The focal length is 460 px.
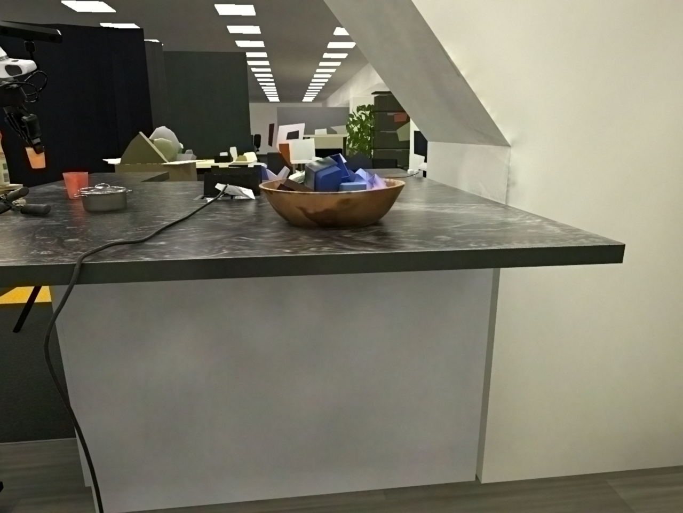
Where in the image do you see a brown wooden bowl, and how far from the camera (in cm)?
[315,216], 99.7 cm

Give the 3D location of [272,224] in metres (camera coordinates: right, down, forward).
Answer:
(-0.162, -0.076, 1.089)

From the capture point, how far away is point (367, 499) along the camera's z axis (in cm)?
154.0

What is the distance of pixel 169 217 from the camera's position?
1.188 meters

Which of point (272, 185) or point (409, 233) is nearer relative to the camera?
point (409, 233)

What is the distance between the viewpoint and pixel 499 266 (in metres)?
0.866

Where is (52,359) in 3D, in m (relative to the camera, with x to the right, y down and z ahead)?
(-1.569, 0.561, 2.501)

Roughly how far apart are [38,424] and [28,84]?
152.2 cm

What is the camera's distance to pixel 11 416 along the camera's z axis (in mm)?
2002

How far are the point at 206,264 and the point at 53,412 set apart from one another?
173.7 centimetres

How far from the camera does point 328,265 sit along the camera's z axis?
0.828m

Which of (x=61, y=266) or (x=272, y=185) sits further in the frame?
(x=272, y=185)

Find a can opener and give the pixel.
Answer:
[5,200]

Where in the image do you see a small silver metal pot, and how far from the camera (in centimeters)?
[93, 206], 124.9 centimeters

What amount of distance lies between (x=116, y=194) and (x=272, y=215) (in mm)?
451

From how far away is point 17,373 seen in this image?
2364 millimetres

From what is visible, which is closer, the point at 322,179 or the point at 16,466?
the point at 322,179

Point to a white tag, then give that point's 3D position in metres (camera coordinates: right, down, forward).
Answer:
(248,193), at (-0.302, -0.205, 1.494)

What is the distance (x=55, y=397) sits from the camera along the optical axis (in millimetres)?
2142

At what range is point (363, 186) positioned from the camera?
105.3cm

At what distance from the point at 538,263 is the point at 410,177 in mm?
1317
